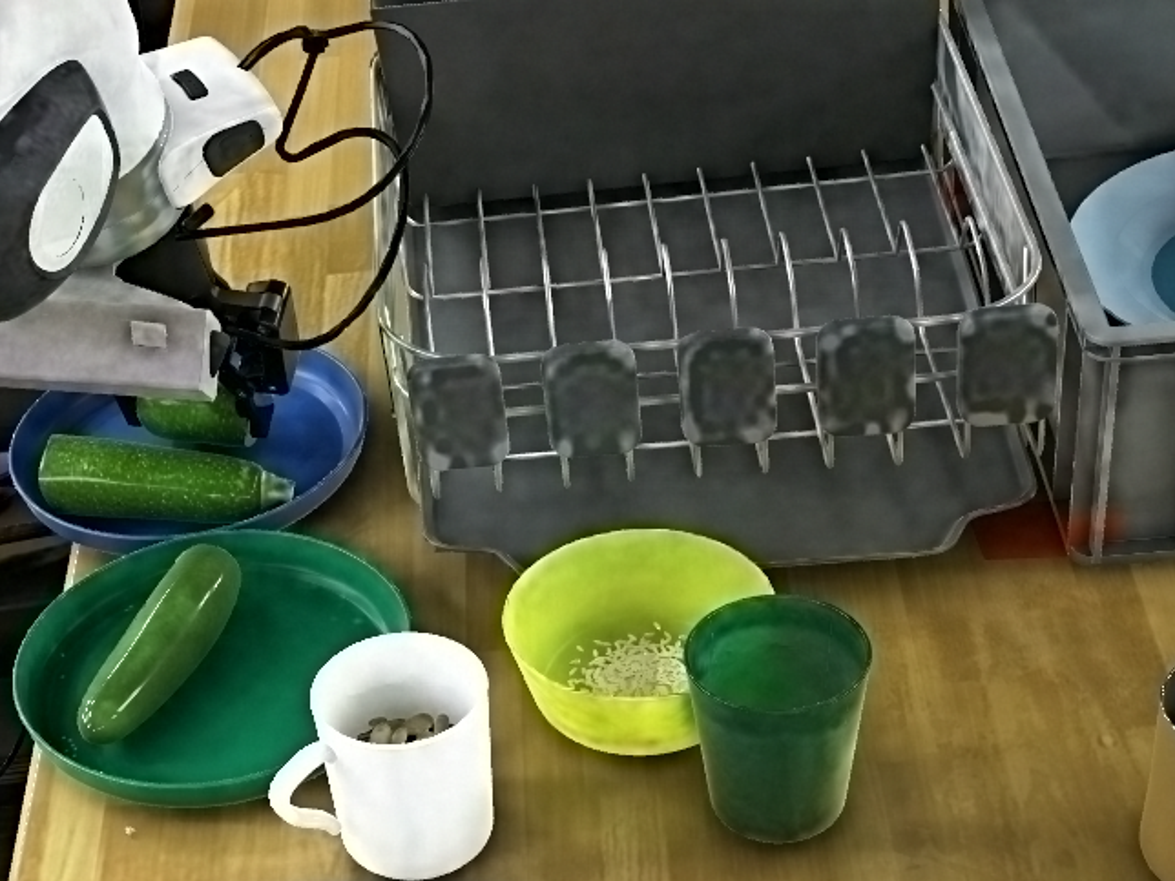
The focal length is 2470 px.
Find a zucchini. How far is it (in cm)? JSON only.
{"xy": [194, 476], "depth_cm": 122.7}
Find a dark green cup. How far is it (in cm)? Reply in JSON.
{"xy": [750, 661], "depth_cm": 104.5}
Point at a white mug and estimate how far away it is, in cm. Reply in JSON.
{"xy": [387, 787], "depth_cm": 100.0}
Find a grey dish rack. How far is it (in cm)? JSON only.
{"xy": [573, 407], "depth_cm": 111.0}
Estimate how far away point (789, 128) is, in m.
1.35
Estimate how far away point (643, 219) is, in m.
1.37
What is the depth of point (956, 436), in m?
1.15
